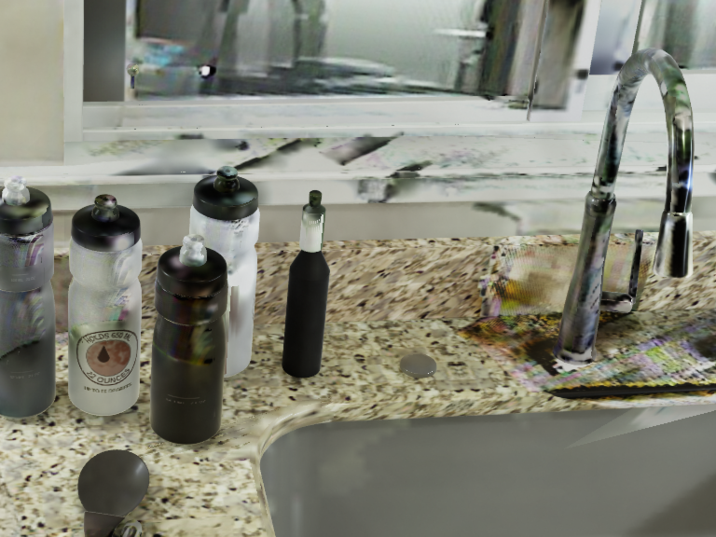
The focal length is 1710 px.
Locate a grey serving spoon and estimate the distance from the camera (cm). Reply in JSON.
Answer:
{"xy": [112, 475], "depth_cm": 164.9}

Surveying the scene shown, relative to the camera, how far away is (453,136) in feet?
6.27

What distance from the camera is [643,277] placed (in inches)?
77.84

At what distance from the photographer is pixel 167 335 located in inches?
64.83

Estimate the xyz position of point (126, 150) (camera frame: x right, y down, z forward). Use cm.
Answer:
(-24.7, -12.6, 181.7)

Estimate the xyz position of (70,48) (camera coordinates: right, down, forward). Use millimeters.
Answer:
(-298, -228, 1765)

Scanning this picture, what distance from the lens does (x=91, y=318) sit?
65.79 inches

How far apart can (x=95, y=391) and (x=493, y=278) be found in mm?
485

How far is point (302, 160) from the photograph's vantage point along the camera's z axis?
6.014ft

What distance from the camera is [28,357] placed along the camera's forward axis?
168.0 centimetres

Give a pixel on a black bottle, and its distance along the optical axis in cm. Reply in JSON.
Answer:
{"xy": [305, 360], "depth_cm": 181.6}

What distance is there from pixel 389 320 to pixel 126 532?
474 millimetres

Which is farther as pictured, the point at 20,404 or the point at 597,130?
the point at 597,130

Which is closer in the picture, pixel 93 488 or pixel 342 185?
pixel 93 488

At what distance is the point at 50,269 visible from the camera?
5.424 ft

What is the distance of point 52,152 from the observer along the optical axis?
176.6cm

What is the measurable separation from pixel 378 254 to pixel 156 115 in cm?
28.8

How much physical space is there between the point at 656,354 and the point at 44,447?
2.281 feet

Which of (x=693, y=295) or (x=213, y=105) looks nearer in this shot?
(x=213, y=105)
